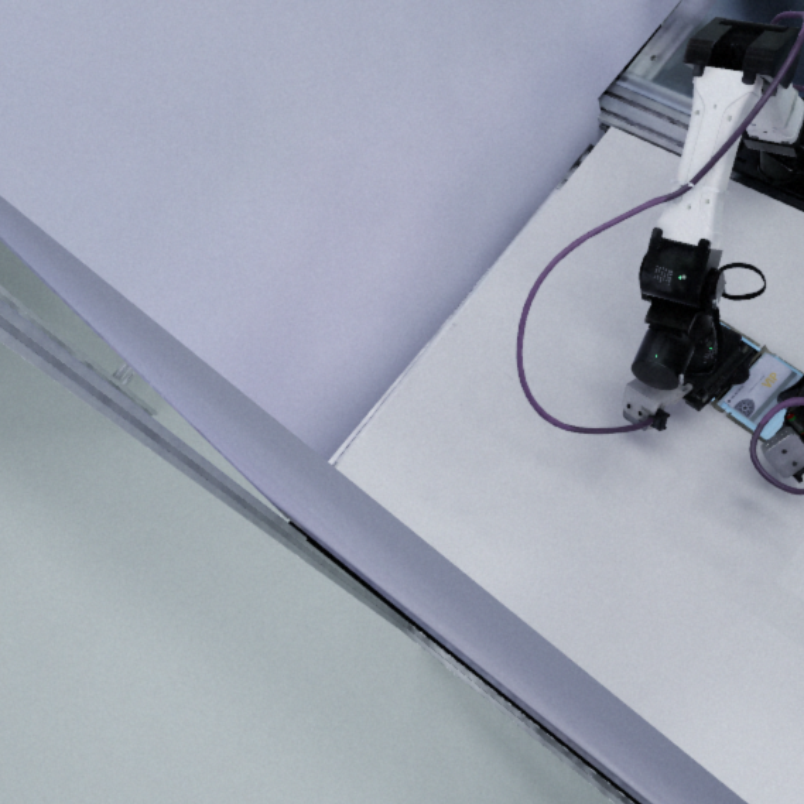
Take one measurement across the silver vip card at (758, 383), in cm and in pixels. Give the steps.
Real size ≈ 8.5 cm
Opposite edges: (736, 409), (780, 361)
Size in pixels = √((780 - 736)² + (409 - 361)²) = 65 px
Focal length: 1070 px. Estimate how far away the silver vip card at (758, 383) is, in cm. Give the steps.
Depth = focal length · real size / size in pixels = 1070 · 8.5 / 65 = 139.9 cm
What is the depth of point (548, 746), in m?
1.85
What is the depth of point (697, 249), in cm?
112.4
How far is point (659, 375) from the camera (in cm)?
119.1
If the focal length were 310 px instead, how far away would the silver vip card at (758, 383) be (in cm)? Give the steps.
Depth = focal length · real size / size in pixels = 310 · 8.5 / 65 = 40.5 cm
